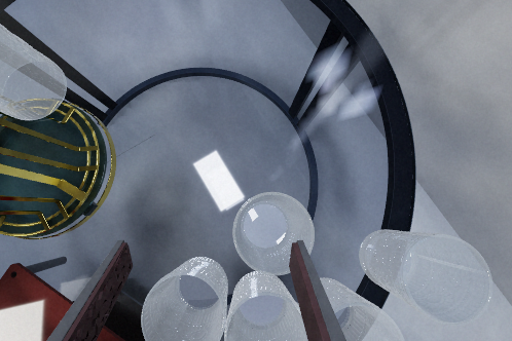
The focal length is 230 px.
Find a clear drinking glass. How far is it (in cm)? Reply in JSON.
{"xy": [266, 231], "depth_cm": 31.1}
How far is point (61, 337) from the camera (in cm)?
8.7
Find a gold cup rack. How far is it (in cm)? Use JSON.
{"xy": [22, 183], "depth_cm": 32.8}
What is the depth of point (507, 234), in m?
0.574
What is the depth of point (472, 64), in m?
0.451
